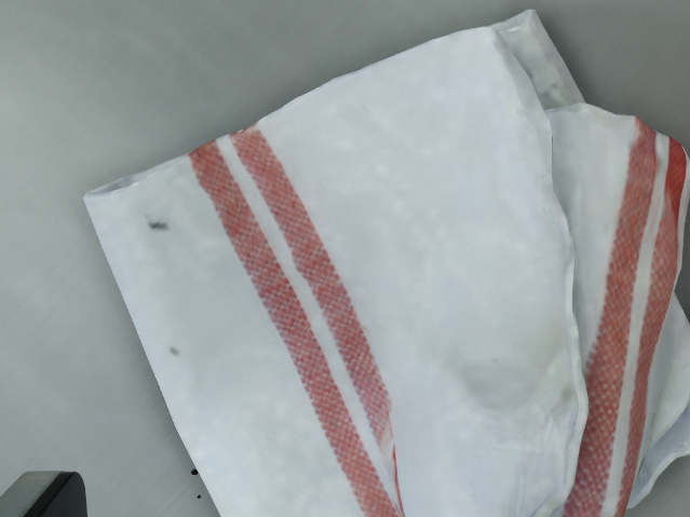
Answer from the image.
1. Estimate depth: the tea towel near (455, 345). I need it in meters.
The depth is 0.221 m.
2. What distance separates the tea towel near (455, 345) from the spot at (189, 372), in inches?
I'd say 3.2 in.
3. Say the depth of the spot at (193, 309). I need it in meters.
I'd say 0.235 m.
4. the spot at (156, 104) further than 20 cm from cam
yes
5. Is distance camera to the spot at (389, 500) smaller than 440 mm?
yes
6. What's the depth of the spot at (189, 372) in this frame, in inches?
The spot at (189, 372) sits about 9.6 in away.
